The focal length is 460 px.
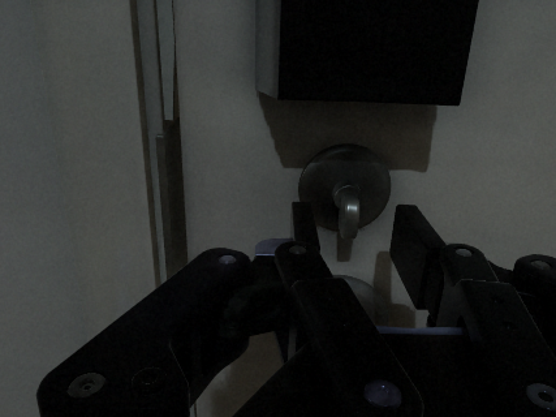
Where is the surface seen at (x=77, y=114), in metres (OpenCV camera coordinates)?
(-0.075, -0.035, 0.174)

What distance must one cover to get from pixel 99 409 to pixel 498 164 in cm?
18.3

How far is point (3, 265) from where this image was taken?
21.1 centimetres

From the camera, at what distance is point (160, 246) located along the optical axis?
20.6 centimetres

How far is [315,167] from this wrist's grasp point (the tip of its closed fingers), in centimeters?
3.5

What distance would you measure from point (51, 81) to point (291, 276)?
12.2 centimetres

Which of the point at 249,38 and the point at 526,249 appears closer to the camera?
the point at 249,38

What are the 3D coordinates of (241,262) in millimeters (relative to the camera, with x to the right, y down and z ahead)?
(-9, 14, 115)

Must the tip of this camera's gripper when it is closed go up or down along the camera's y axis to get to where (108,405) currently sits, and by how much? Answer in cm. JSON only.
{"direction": "down", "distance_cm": 2.4}

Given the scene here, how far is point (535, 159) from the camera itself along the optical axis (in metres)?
0.197

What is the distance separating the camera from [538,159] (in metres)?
0.197

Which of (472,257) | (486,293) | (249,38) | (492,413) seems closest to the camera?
(492,413)

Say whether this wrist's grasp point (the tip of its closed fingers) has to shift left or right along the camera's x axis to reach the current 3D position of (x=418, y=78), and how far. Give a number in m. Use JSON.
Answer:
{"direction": "right", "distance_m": 0.019}

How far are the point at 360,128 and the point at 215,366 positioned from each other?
0.117 metres

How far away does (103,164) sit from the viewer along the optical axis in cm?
18.2

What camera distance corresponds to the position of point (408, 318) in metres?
0.229

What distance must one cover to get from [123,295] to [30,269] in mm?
45

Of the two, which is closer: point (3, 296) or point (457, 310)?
point (457, 310)

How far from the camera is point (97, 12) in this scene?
16.0cm

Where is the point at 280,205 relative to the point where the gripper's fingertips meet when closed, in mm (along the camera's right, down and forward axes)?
(-25, -8, 34)

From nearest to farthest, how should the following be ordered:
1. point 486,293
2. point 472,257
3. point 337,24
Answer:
point 486,293
point 472,257
point 337,24

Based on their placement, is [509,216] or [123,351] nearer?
[123,351]

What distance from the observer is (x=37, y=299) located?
218 mm

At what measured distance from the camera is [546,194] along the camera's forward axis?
0.204 meters

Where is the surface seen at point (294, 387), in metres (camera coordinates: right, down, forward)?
(0.003, 0.031, 0.080)

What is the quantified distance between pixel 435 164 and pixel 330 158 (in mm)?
47

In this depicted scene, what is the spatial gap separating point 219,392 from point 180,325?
0.560ft
